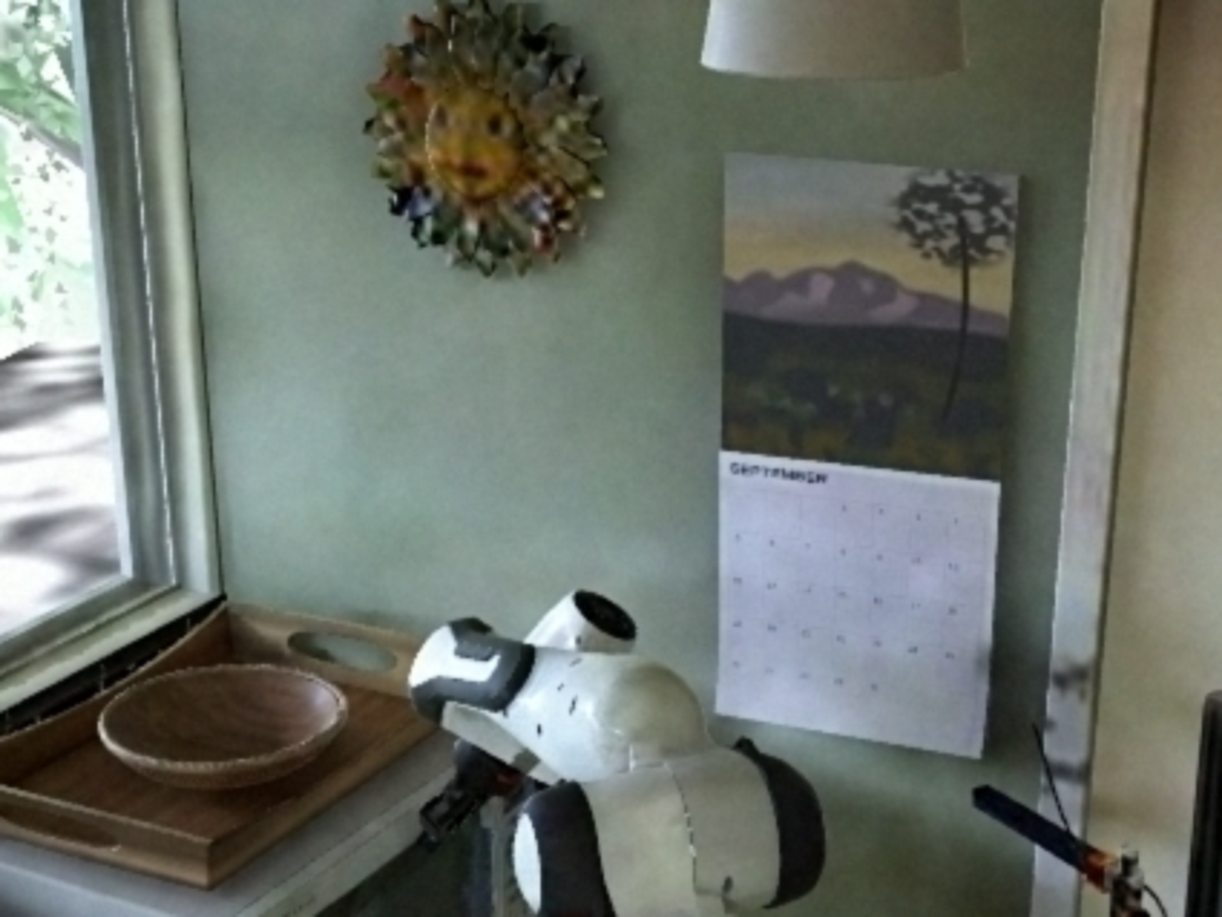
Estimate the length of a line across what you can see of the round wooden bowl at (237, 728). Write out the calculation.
Physical span: about 24.6 cm
Edges: (98, 725), (341, 725)
Apparent span = 341 - 98 = 243 px
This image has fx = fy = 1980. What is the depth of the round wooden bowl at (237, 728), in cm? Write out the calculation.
Depth = focal length * physical span / apparent span = 1980 * 24.6 / 243 = 200.4 cm
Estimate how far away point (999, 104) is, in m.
1.867
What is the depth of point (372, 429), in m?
2.293
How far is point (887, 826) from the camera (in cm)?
217.0
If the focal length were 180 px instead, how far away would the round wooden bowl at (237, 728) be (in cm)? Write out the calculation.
Depth = focal length * physical span / apparent span = 180 * 24.6 / 243 = 18.2 cm
